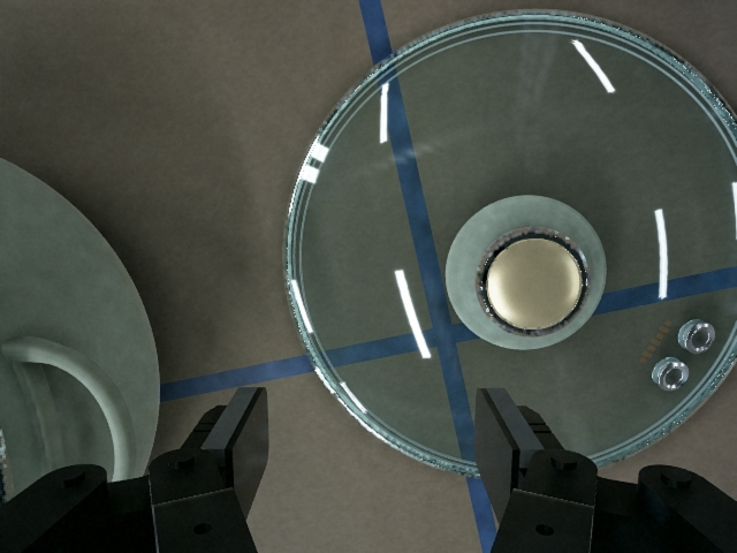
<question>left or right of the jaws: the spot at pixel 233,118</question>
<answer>left</answer>
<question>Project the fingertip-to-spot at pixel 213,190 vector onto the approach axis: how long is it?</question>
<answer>approx. 16.4 cm</answer>
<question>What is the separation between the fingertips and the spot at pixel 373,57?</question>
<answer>approx. 19.6 cm</answer>
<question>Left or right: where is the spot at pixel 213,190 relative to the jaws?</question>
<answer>left</answer>
